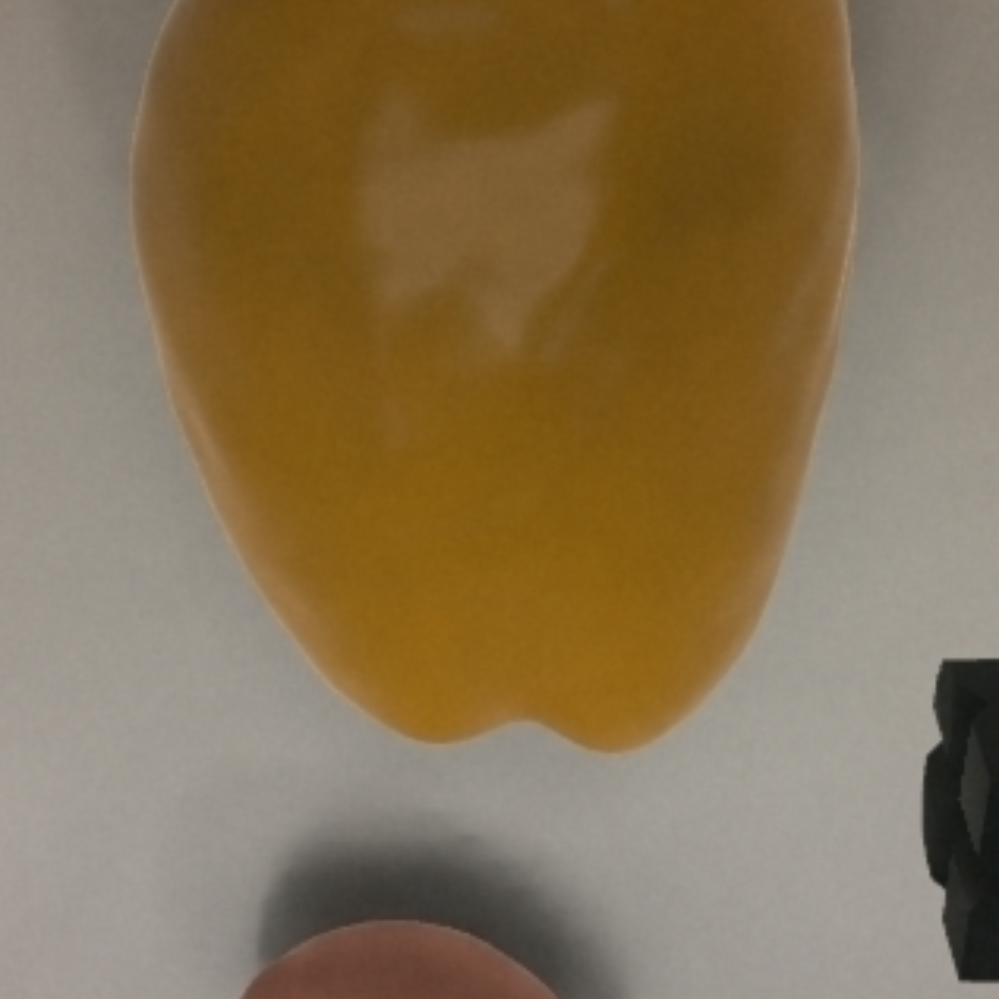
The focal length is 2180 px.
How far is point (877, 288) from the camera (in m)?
0.273
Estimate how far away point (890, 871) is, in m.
0.327
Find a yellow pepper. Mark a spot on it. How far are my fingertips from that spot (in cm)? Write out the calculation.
Where the fingertips would meet: at (401, 720), depth ~ 16.2 cm
Yellow pepper: at (603, 190), depth ~ 18.9 cm
Ahead = object depth - fingertip depth = 18.9 - 16.2 = 2.7 cm
Right of the fingertips ~ 1.6 cm
Down from the fingertips ~ -4.5 cm
Total distance = sqrt(ahead**2 + right**2 + down**2) = sqrt(2.7**2 + 1.6**2 + (-4.5)**2) = 5.5 cm
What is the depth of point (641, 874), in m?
0.328
